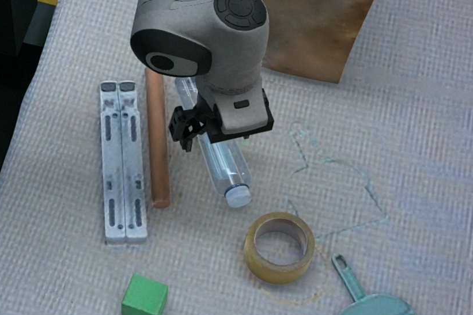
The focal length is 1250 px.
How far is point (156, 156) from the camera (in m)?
1.890
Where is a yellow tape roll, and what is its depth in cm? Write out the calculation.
Pixel: (298, 267)
Opposite edges: (267, 282), (290, 213)
Span in the image = √((290 - 267)² + (282 - 213)²) = 73 px
Actual span ≈ 10.7 cm
Depth = focal length × actual span / span in the image = 1250 × 10.7 / 73 = 183.2 cm
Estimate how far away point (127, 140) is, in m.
1.917
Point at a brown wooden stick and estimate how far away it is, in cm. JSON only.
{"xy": [154, 132], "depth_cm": 191.2}
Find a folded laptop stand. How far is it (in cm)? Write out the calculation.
Pixel: (131, 137)
Opposite edges: (102, 162), (142, 160)
Span in the image = √((142 - 102)² + (162 - 160)²) = 40 px
Actual span ≈ 6.2 cm
Depth = focal length × actual span / span in the image = 1250 × 6.2 / 40 = 193.8 cm
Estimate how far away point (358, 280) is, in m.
1.827
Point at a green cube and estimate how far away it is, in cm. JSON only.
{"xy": [147, 311], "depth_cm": 174.4}
